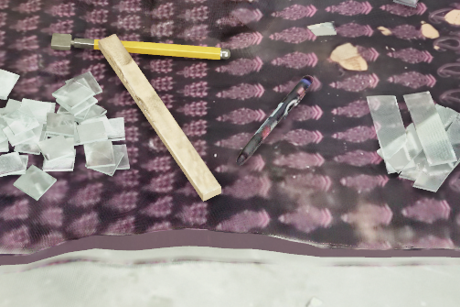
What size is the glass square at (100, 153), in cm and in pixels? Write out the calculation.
True size ≈ 2.7 cm
Edges: (85, 156), (113, 152)
Apparent size = √((113 - 85)² + (156 - 152)²) = 28 px
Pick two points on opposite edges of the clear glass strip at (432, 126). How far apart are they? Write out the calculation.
True size ≈ 2.7 cm
Edges: (417, 133), (442, 123)
Apparent size = √((442 - 417)² + (133 - 123)²) = 27 px
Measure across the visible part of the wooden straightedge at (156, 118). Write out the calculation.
True size ≈ 2.2 cm
Edges: (150, 123), (168, 110)
Apparent size = √((168 - 150)² + (123 - 110)²) = 22 px
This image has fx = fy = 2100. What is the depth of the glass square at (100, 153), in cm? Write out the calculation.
Depth = focal length · true size / apparent size = 2100 · 2.7 / 28 = 202.5 cm
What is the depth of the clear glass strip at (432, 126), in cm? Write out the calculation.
Depth = focal length · true size / apparent size = 2100 · 2.7 / 27 = 210.0 cm
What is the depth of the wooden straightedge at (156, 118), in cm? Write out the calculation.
Depth = focal length · true size / apparent size = 2100 · 2.2 / 22 = 210.0 cm
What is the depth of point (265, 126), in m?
2.004
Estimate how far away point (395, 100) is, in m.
2.056
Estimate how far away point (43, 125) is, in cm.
200.8
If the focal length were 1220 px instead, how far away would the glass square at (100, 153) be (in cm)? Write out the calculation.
Depth = focal length · true size / apparent size = 1220 · 2.7 / 28 = 117.6 cm
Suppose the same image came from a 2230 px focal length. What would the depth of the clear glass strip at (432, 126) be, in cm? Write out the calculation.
Depth = focal length · true size / apparent size = 2230 · 2.7 / 27 = 223.0 cm
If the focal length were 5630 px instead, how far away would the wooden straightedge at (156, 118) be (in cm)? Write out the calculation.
Depth = focal length · true size / apparent size = 5630 · 2.2 / 22 = 563.0 cm
